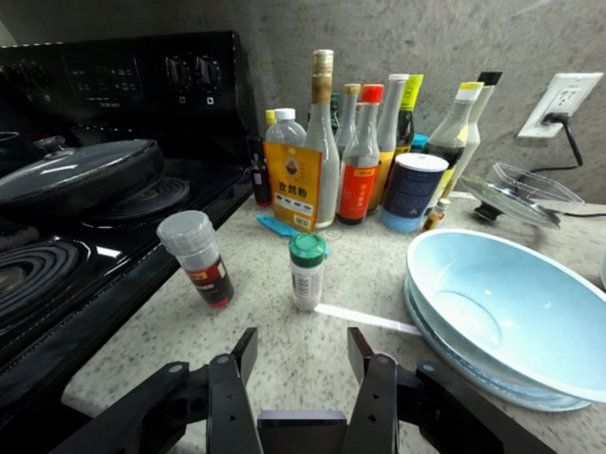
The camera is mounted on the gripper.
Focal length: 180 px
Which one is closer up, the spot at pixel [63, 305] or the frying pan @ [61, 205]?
the spot at pixel [63, 305]
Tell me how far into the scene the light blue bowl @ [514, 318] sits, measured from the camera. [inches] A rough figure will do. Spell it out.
nine inches
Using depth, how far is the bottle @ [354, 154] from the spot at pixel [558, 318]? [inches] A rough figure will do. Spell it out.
thirteen inches
